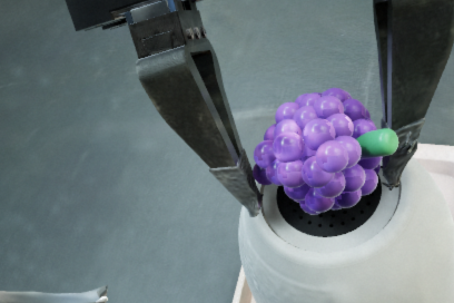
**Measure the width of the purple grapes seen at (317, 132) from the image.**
1.8 inches

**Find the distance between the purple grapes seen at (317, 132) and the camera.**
6.4 inches

